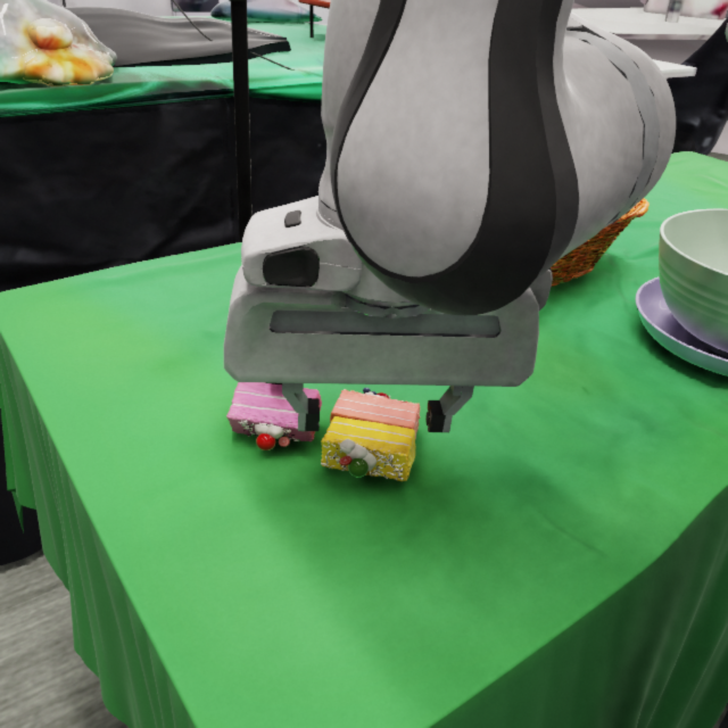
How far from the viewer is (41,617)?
1.217m

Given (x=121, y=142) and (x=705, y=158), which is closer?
(x=121, y=142)

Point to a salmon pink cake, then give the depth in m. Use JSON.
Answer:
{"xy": [358, 403], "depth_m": 0.544}

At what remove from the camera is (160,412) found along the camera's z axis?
567 millimetres

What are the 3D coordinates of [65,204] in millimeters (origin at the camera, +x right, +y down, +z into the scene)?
(-449, -240, 1063)

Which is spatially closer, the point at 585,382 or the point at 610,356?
the point at 585,382

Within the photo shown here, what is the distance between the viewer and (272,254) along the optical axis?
15.26 inches

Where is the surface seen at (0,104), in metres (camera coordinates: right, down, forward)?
(-0.498, -0.356, 0.968)

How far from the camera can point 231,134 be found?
46.29 inches

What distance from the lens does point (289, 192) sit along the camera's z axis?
1.296 meters

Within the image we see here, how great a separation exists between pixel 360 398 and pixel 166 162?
74.7 centimetres

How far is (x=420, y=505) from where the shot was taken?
0.490 meters

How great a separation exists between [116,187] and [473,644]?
3.078 ft

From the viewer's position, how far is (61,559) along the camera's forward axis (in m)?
0.686

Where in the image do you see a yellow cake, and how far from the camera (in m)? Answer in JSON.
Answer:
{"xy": [397, 452], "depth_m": 0.495}

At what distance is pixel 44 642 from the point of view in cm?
117.6

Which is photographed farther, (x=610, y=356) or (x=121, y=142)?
(x=121, y=142)

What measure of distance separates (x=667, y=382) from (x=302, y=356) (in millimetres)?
369

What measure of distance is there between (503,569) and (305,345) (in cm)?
18.8
